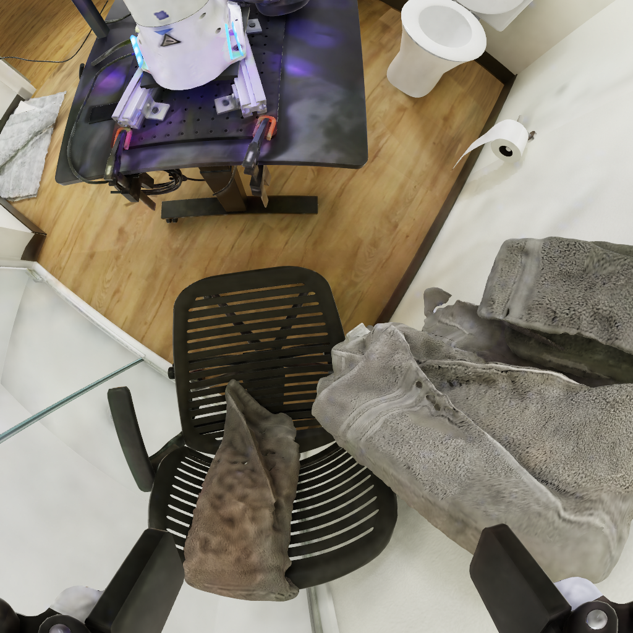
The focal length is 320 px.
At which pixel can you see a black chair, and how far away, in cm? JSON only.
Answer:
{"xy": [267, 373], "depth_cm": 79.5}

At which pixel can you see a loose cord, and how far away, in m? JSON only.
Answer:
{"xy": [76, 174], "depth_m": 0.412}

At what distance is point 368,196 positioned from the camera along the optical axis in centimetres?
122.9

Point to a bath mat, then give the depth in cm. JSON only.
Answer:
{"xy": [21, 167], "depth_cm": 99.5}

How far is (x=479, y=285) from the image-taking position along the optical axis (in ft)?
2.342

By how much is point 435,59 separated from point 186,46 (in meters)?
1.028

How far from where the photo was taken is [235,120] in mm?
441

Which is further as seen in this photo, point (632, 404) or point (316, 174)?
point (316, 174)

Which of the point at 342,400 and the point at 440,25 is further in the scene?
the point at 440,25

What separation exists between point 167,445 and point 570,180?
1.135 meters

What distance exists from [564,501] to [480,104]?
1790mm

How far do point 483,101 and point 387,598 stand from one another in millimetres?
2004

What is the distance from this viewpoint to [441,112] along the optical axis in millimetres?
1229

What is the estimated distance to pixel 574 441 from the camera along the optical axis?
21.1 centimetres

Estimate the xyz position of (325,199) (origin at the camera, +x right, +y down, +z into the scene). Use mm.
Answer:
(36, -470, 1212)

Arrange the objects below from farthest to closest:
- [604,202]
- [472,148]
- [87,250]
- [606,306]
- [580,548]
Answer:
[87,250] → [472,148] → [604,202] → [606,306] → [580,548]

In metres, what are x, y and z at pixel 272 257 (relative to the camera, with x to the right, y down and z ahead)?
(-0.173, -0.231, 1.210)

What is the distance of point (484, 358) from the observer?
18.71 inches

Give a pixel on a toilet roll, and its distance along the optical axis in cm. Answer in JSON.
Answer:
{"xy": [507, 135], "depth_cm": 72.1}

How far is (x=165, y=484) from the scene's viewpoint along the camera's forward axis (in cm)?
50.1

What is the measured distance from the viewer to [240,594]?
13.85 inches

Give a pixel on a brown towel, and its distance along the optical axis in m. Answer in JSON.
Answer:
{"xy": [237, 525], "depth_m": 0.457}
